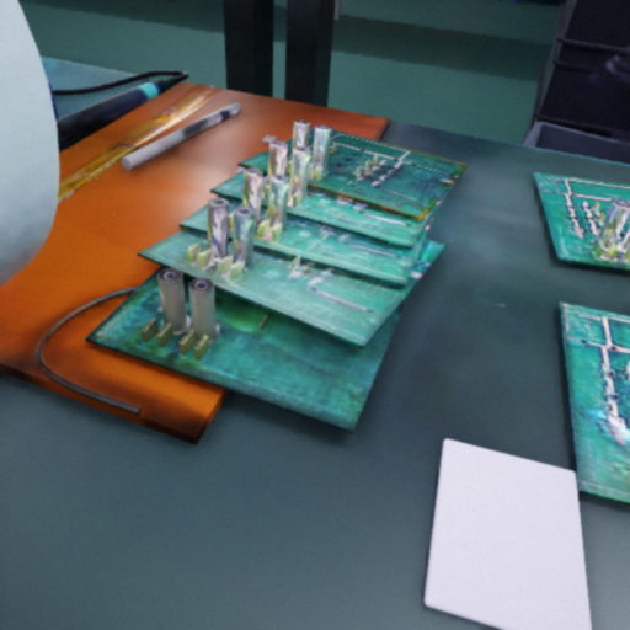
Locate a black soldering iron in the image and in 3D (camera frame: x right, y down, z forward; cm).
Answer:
(71, 124), at (-18.4, -14.4, 41.8)

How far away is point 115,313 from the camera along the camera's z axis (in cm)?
26.3

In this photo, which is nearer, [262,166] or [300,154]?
[300,154]

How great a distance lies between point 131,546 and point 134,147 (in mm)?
311

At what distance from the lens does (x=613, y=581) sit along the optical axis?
0.624 feet

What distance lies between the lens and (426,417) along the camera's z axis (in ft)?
0.789

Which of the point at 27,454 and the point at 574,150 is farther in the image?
the point at 574,150

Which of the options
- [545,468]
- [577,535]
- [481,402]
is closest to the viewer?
[577,535]

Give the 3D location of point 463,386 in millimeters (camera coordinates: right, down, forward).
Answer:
(69, 33, 256)

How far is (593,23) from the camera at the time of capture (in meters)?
1.009

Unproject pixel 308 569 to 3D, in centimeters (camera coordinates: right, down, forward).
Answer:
(-0.2, 8.6, 18.7)

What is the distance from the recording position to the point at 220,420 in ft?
0.764

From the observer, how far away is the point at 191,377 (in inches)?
9.36

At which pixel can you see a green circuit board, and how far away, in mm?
(261,282), 271 mm

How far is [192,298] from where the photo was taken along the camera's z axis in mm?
237

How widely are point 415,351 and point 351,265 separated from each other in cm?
5.5

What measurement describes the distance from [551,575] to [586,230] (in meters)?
0.247

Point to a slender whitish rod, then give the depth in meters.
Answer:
[166, 142], 0.404 meters

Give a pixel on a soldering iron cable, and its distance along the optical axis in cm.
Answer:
(99, 87), 51.5 cm

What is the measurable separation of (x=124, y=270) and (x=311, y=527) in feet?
0.567

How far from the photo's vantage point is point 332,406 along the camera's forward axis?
0.230 meters
